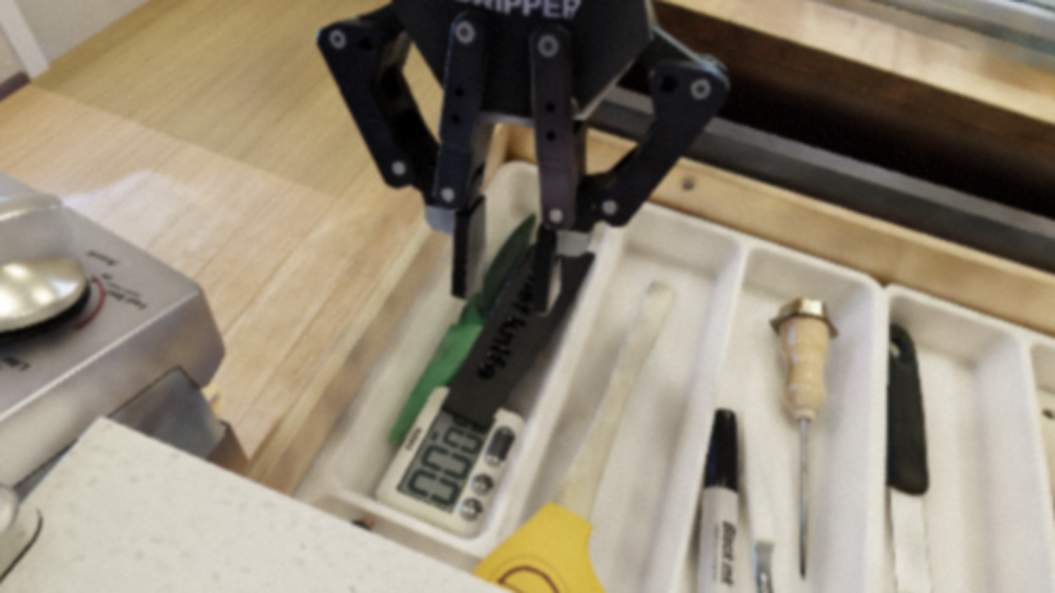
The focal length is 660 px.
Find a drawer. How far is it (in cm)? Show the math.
Location: (892, 238)
Edge pixels: (923, 294), (956, 191)
Size in the image = sqrt((956 - 923)**2 + (294 - 191)**2) = 108 px
Physical size ~ 7.5 cm
Distance from the camera = focal length * physical size / size in the image = 660 * 7.5 / 108 = 45.8 cm
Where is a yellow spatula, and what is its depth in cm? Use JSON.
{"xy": [564, 564], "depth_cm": 30.8}
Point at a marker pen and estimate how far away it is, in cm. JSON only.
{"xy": [723, 512], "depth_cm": 37.0}
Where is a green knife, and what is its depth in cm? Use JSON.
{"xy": [442, 377], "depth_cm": 41.5}
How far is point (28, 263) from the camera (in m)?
0.231
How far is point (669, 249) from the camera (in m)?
0.500
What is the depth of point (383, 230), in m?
1.506
